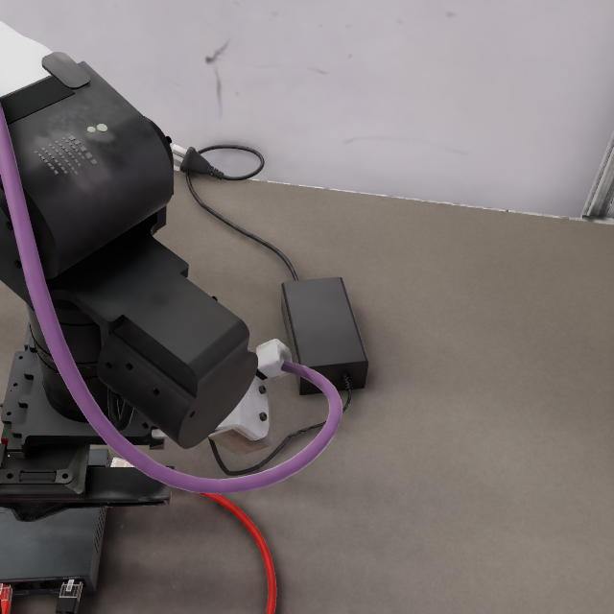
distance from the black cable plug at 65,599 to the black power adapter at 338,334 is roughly 29.3 centimeters
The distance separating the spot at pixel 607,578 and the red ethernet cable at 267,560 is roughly 24.5 centimeters.
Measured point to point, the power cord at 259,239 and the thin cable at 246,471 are 27.2 centimeters apart.
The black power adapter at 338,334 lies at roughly 62.2 centimeters from the camera.
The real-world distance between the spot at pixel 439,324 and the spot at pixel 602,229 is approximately 25.8 centimeters.
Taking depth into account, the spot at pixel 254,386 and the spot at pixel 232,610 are 16.3 centimeters apart.
